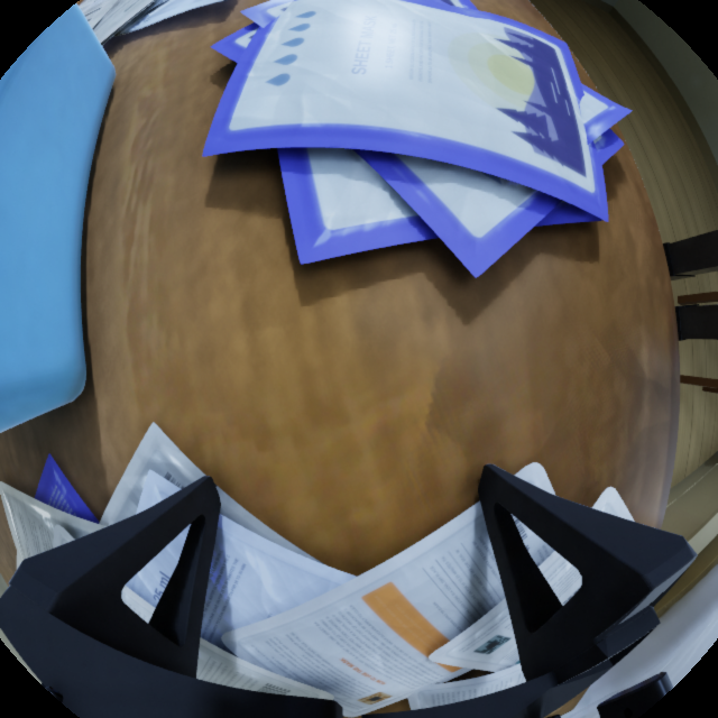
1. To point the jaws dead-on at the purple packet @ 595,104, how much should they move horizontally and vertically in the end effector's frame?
Approximately 12.1 centimeters to the right and 16.5 centimeters up.
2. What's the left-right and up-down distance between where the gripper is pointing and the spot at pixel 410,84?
2.4 centimeters to the right and 14.4 centimeters up, then it's aligned.
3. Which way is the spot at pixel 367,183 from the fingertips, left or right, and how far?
0.8 centimeters to the right or so.
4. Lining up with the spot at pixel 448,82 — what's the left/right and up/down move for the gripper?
About 3.9 centimeters to the right and 14.8 centimeters up.
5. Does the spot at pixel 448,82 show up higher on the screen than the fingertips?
Yes.
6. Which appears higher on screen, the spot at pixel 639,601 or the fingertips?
In the photo, the fingertips appear higher than the spot at pixel 639,601.
